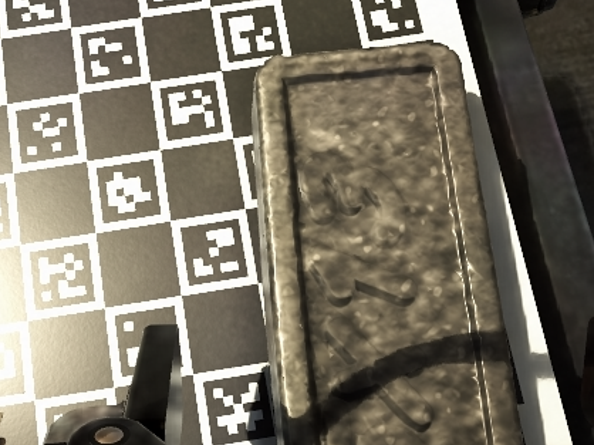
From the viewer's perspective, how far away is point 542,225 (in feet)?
0.867

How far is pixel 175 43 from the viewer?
0.723 ft

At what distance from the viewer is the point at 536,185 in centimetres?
26.7

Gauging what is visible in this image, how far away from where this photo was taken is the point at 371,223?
184 millimetres

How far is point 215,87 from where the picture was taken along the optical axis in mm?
218

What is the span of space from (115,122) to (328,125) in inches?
2.46

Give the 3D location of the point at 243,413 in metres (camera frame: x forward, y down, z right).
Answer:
(0.199, 0.047, -0.013)

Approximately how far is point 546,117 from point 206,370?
5.71 inches

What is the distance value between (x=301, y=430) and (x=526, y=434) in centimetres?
6.4

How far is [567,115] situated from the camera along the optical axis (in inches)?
41.95

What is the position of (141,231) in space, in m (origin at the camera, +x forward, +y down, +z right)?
(0.208, 0.002, -0.041)

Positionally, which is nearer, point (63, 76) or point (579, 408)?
point (63, 76)

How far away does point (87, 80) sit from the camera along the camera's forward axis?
21.6 cm

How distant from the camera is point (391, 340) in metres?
0.179

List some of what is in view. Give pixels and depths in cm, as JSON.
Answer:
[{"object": "rectangular block", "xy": [424, 299], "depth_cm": 18.1}]

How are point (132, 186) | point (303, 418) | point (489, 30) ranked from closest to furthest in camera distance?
point (303, 418) → point (132, 186) → point (489, 30)

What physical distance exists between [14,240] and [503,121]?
162mm

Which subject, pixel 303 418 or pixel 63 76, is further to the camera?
pixel 63 76
